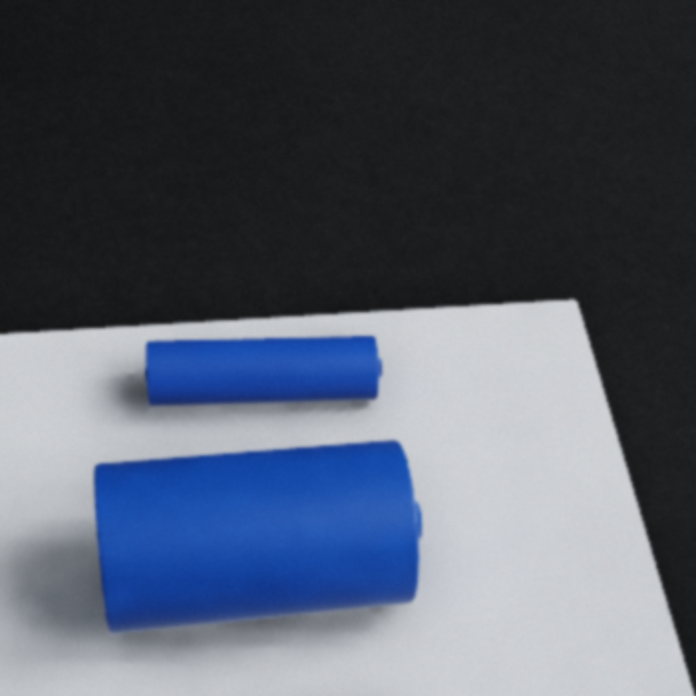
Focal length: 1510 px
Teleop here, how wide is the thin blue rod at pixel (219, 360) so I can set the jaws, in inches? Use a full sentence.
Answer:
The breadth of the thin blue rod at pixel (219, 360) is about 0.6 inches.
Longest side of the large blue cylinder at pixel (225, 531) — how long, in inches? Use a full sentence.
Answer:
A ruler laid along the large blue cylinder at pixel (225, 531) would read about 2.3 inches.
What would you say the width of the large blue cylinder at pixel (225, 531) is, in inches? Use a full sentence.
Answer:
A grasp on the large blue cylinder at pixel (225, 531) requires a jaw opening of about 1.3 inches.
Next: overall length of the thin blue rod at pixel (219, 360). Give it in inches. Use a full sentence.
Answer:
In the real world, the longest dimension of the thin blue rod at pixel (219, 360) is about 2.0 inches.
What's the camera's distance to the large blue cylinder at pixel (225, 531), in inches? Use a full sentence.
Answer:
The depth of the large blue cylinder at pixel (225, 531) is 10.9 inches.
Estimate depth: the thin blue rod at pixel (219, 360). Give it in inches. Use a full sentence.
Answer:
The estimated depth of the thin blue rod at pixel (219, 360) from the camera is 12.6 inches.
